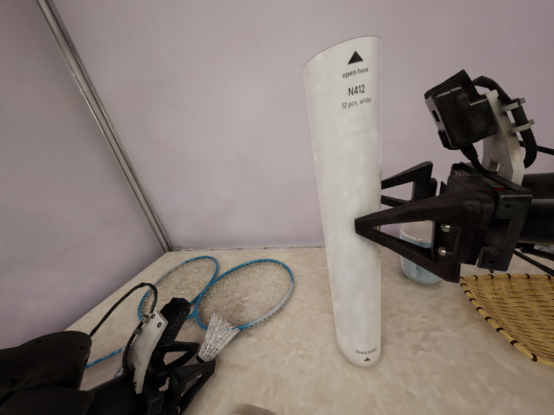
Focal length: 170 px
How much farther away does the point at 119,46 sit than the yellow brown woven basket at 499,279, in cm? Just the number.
20.4

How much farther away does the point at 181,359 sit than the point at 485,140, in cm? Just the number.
13.8

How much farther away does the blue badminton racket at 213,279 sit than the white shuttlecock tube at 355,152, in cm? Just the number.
34.6

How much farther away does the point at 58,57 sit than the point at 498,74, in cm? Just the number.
18.3

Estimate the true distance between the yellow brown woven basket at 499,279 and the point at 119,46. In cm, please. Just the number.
106.0

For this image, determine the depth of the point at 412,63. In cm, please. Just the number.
36.7

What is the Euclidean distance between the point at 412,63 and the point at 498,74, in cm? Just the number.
15.8

